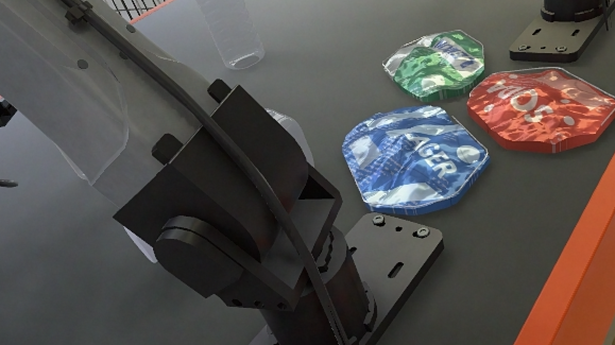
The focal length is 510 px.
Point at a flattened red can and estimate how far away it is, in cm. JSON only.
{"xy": [514, 118], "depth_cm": 43.3}
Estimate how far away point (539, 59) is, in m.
0.513
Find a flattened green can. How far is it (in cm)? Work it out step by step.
Location: (450, 74)
Edge pixels: (388, 76), (484, 57)
Size in the image = sqrt((484 - 388)**2 + (76 - 57)**2) = 98 px
Real size ~ 10.4 cm
Depth = focal length * real size / size in the image = 510 * 10.4 / 98 = 54.1 cm
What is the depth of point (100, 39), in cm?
21.2
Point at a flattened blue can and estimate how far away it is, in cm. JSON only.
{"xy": [424, 179], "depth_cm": 40.5}
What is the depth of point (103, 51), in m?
0.211
